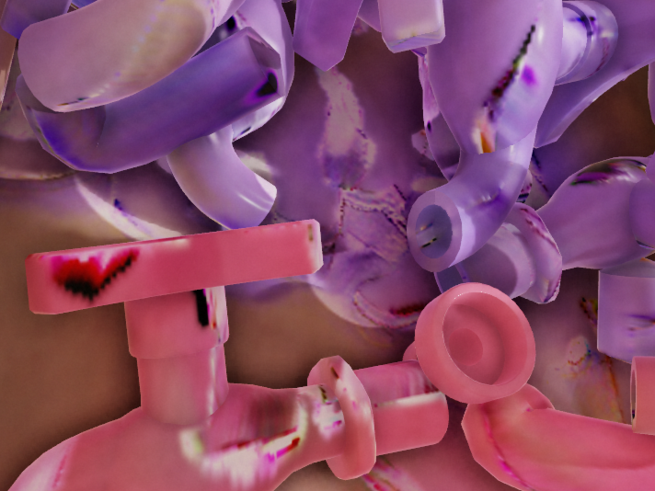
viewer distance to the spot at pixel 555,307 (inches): 6.3
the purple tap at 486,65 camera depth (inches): 4.6
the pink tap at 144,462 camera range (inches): 3.8
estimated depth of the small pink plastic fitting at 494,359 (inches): 5.0
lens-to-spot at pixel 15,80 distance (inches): 5.5
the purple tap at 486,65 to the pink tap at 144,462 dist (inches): 3.9
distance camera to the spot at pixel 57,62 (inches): 3.6
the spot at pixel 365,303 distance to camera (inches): 5.7
